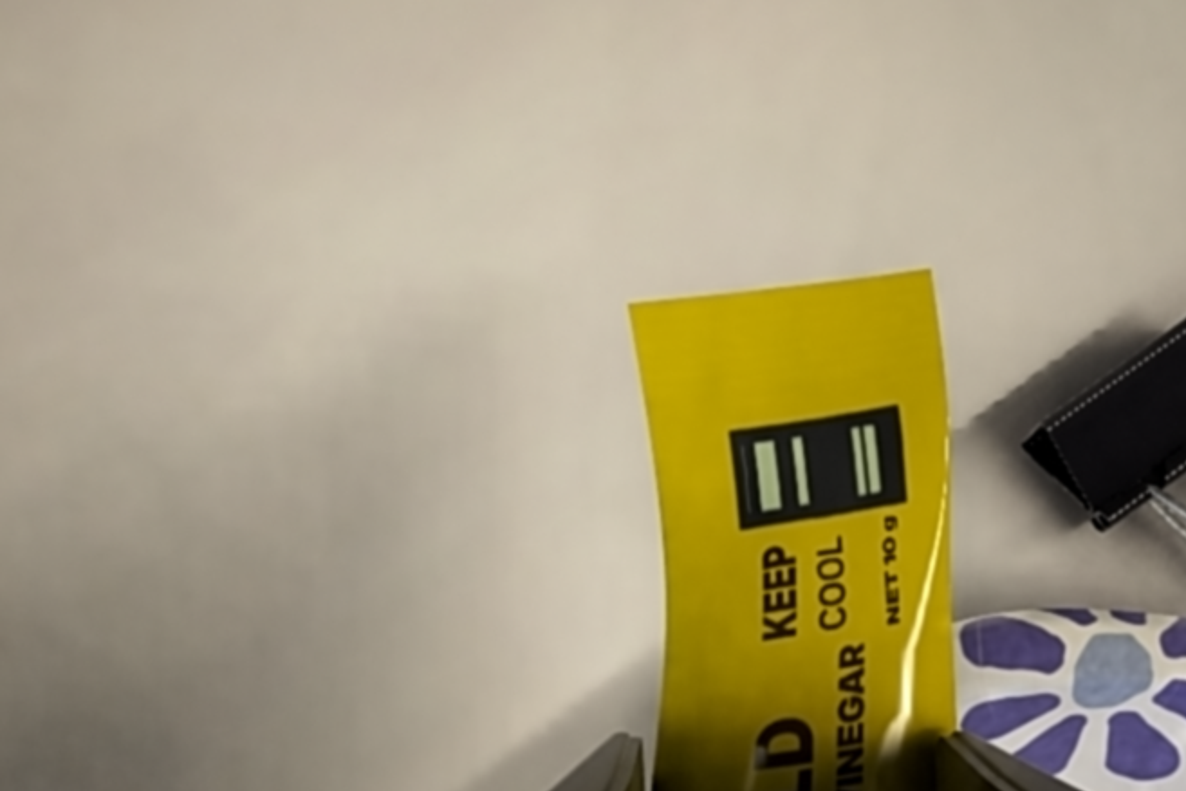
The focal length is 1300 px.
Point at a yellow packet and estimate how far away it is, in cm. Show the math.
Position in the image: (793, 439)
Edge pixels: (655, 755), (934, 749)
Span in the image = √((934 - 655)² + (755 - 749)²) = 279 px
Real span ≈ 2.6 cm
Distance = focal length × real span / span in the image = 1300 × 2.6 / 279 = 12.1 cm
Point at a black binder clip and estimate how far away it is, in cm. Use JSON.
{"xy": [1130, 423], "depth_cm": 19.8}
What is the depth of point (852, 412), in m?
0.125
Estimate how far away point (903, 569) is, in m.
0.121
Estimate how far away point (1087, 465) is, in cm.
19.8
